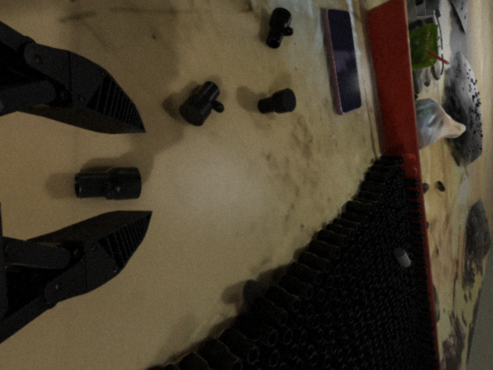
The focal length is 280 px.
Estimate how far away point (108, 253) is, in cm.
13.4
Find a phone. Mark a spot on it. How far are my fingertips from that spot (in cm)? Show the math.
Where the fingertips would meet: at (131, 172), depth ≈ 18.0 cm
Phone: at (337, 18), depth ≈ 46.1 cm
Forward = object depth - fingertip depth = 46.1 - 18.0 = 28.1 cm
Right of the fingertips ≈ 22.2 cm
Down from the fingertips ≈ -26.2 cm
Total distance = √(forward² + right² + down²) = √(28.1² + 22.2² + (-26.2)²) = 44.4 cm
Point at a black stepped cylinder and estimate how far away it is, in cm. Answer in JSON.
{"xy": [105, 187], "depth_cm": 20.0}
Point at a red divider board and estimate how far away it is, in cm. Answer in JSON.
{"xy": [398, 139], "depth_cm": 61.5}
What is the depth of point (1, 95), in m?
0.084
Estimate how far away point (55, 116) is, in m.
0.131
